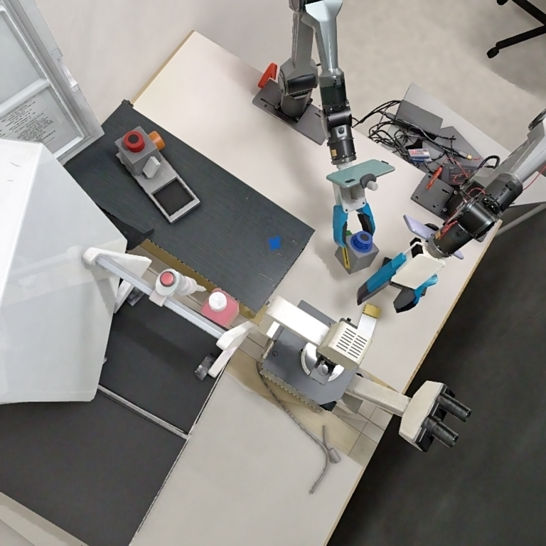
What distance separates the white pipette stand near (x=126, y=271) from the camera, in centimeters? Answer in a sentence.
The camera is 76.6 cm from the white pipette stand near (x=126, y=271).

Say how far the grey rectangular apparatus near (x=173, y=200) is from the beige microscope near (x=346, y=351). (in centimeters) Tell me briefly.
Around 57.5 cm.

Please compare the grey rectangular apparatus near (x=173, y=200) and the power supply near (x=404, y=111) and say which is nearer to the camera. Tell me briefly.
The grey rectangular apparatus, it seems.

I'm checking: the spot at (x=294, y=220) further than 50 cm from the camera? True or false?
true

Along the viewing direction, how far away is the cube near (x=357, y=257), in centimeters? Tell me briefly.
Roughly 108.4 cm.

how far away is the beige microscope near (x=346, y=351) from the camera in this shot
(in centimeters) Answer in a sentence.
Its depth is about 73.0 cm.

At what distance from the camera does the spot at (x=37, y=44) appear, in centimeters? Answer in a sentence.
It's about 75.1 cm away.

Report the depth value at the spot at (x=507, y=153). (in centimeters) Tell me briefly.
145.3 cm, roughly.

